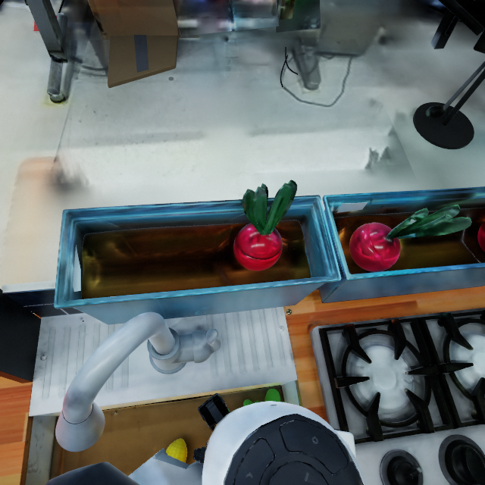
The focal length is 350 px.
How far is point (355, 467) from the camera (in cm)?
16.9
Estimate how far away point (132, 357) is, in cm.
44.2
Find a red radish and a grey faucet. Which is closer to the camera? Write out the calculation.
Red radish: pixel (377, 252), depth ≈ 35.6 cm
Grey faucet: pixel (82, 408), depth ≈ 23.9 cm
Compare the depths: 23.9 < 35.6
Closer: grey faucet
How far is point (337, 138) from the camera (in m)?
1.421
